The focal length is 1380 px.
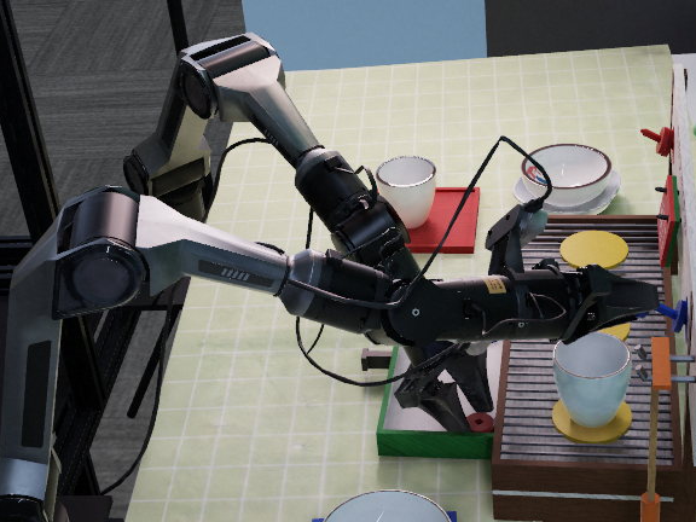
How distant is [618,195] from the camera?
1.792 metres

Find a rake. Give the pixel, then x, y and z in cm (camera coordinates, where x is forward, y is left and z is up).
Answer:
(660, 383), at (109.3, -24.6, -9.7)

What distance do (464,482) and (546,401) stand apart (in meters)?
0.120

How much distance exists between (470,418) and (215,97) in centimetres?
42.9

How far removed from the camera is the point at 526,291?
3.858 ft

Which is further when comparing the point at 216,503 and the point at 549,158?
the point at 549,158

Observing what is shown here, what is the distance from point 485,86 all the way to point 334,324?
100.7cm

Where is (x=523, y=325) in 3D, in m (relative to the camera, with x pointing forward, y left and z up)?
(1.176, -0.149, -0.055)

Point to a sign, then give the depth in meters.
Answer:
[672, 199], 1.347 meters

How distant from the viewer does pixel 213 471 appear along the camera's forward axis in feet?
4.692

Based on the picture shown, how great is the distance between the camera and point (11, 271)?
5.954 feet

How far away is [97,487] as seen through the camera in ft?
6.631

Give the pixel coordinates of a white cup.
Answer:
(596, 370)

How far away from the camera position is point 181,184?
1729 mm

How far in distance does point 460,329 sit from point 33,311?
0.351 m

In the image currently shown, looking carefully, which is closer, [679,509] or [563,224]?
[679,509]

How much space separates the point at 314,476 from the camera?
4.626 ft

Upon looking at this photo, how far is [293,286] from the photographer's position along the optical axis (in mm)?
1120

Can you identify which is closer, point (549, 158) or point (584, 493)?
point (584, 493)

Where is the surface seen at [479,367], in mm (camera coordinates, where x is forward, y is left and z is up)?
(1423, -135, -110)
